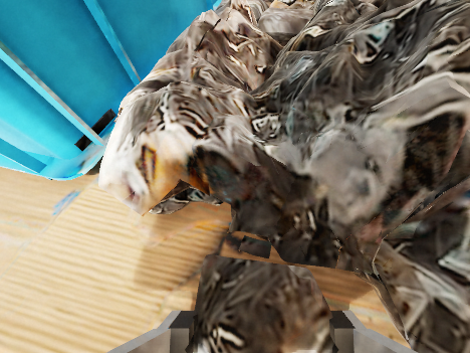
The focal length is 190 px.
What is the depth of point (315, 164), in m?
0.098
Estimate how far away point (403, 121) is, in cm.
7.9
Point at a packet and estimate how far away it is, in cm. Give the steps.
Location: (310, 241)
Edges: (229, 228), (338, 257)
Apparent size = sqrt((338 - 229)^2 + (257 - 228)^2) = 113 px
Physical size ≈ 6.8 cm
Distance from the camera = focal length * physical size / apparent size = 190 * 6.8 / 113 = 11.4 cm
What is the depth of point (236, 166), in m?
0.098
